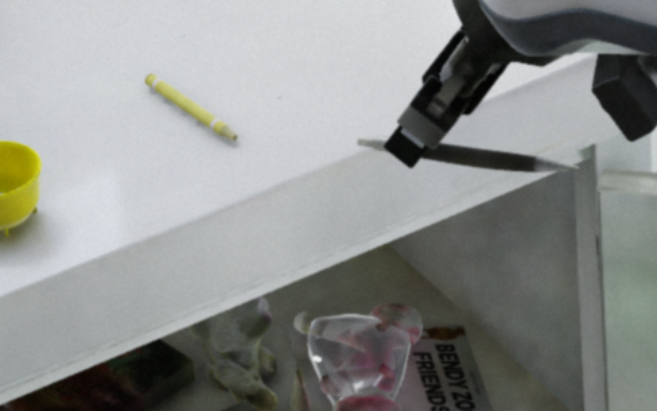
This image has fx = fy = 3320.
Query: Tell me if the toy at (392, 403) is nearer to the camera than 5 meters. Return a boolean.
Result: true
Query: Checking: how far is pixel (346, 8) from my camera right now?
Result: about 2.16 meters
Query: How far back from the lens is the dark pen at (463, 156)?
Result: about 1.93 meters
